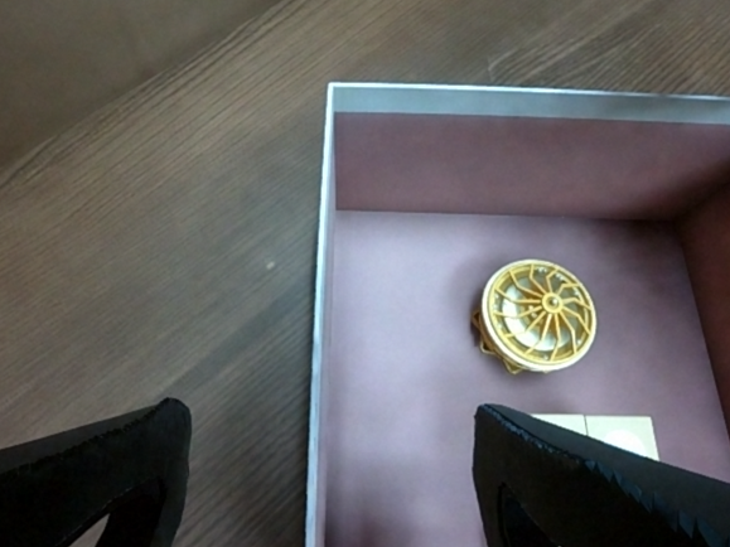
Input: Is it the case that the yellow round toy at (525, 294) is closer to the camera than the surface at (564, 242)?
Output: yes
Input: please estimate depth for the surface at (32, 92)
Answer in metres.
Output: 0.24 metres
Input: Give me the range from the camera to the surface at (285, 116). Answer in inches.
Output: 11 inches
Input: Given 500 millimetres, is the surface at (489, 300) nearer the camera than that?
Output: yes
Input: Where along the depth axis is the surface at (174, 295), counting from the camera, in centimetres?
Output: 23 centimetres
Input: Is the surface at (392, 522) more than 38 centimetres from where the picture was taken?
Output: no
